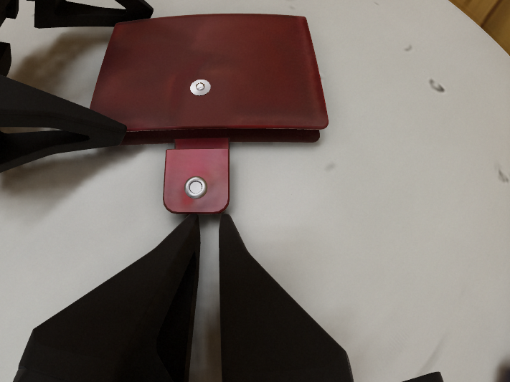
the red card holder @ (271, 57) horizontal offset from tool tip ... Right by 27 millimetres
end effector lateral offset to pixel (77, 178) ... Left by 67 millimetres
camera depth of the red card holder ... 126 millimetres
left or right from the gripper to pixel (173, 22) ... Left
